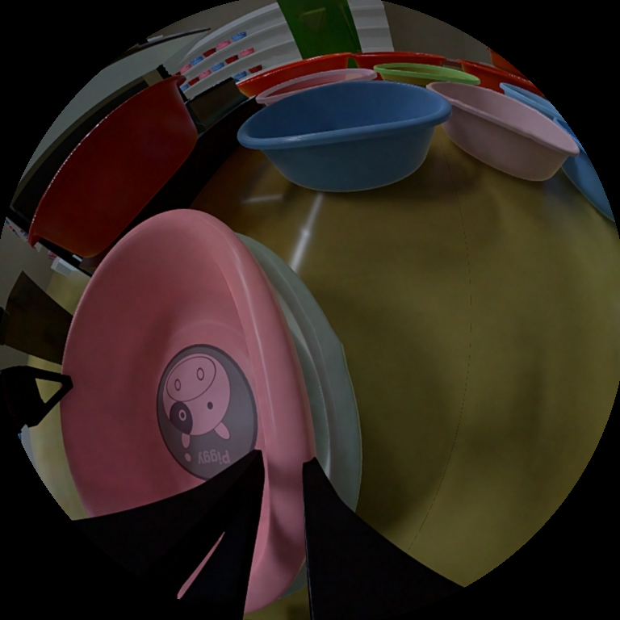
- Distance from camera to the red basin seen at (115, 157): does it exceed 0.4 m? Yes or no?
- No
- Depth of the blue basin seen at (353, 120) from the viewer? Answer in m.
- 0.362 m
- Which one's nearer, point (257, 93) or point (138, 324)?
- Point (138, 324)
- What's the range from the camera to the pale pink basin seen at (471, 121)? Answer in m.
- 0.194 m
